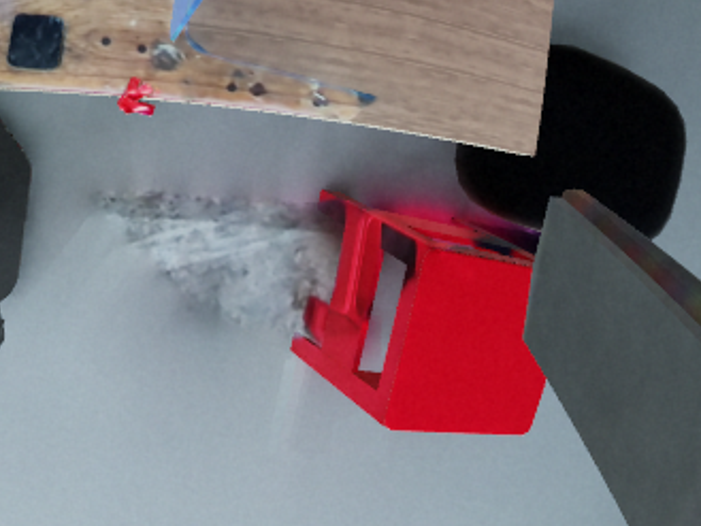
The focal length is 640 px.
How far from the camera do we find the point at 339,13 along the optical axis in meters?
0.569

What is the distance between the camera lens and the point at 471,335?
39.60 inches

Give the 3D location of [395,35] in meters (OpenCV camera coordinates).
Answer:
(0.046, -0.218, 0.591)

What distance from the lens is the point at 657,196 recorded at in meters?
1.250

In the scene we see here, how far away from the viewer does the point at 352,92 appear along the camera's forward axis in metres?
0.589

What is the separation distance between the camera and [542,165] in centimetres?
115.5

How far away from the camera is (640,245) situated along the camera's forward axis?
0.073 m

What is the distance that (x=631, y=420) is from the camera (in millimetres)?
67

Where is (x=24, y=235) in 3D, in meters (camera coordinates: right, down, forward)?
(-0.632, -0.062, 1.143)

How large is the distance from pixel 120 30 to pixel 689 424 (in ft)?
1.803

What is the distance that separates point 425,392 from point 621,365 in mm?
953

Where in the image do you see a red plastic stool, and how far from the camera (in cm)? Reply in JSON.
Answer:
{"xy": [450, 346], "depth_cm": 99.6}

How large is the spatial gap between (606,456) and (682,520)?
0.017 m

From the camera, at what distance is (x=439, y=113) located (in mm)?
624
